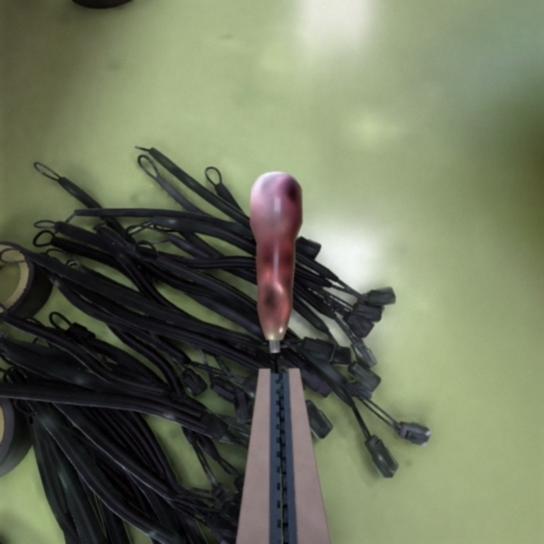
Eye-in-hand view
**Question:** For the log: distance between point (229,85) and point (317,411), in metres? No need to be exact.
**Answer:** Best guess: 0.23m.

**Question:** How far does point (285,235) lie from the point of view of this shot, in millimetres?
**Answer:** Approximately 133mm.

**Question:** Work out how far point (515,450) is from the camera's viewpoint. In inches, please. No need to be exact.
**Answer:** About 6in from the camera.

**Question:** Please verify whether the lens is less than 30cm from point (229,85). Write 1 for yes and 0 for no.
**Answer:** 1

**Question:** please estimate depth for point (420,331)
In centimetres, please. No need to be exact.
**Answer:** Looks like 18cm.

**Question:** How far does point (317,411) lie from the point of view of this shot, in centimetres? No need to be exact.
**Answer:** About 15cm from the camera.

